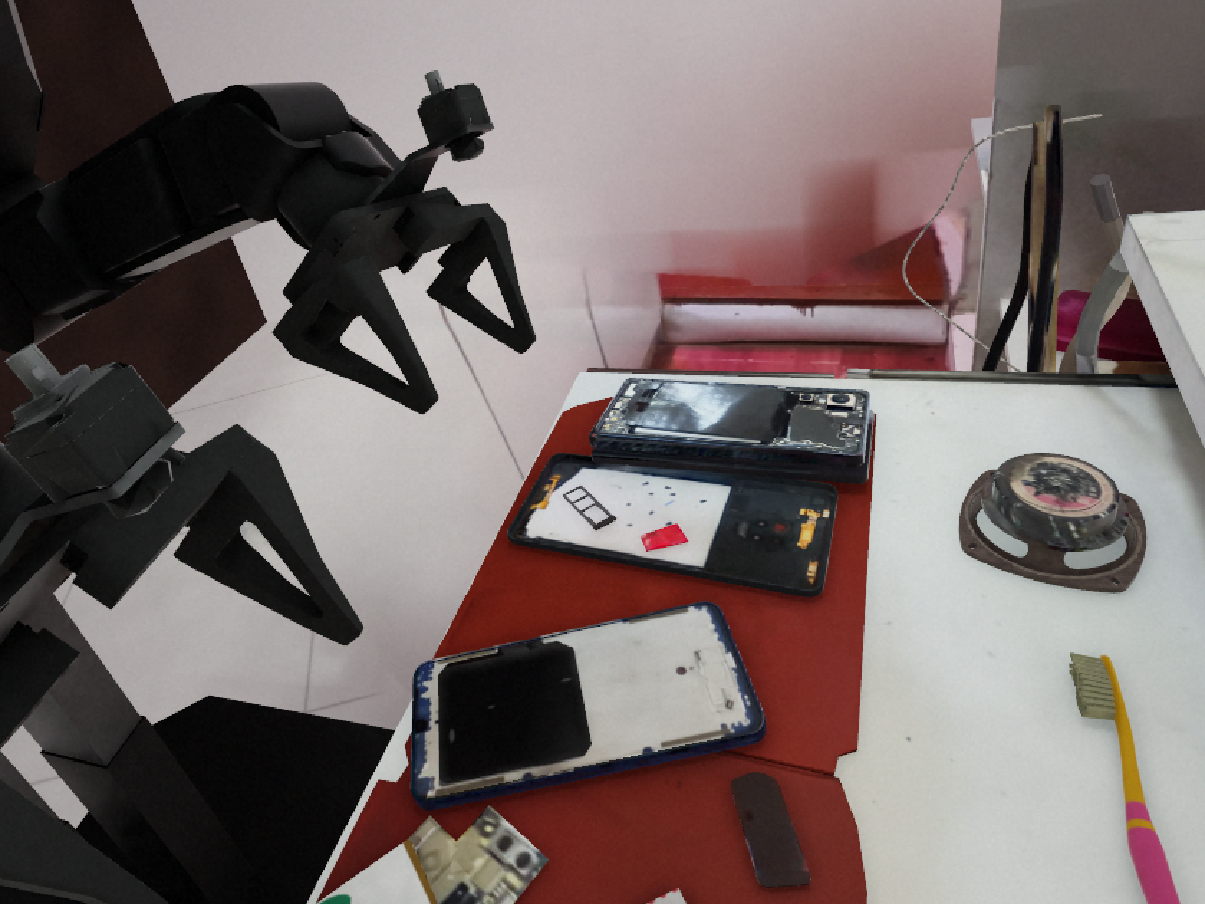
From the camera's point of view, which is nearer: the open phone at (833,423) or the circuit board?
(A) the open phone
(B) the circuit board
Answer: (B) the circuit board
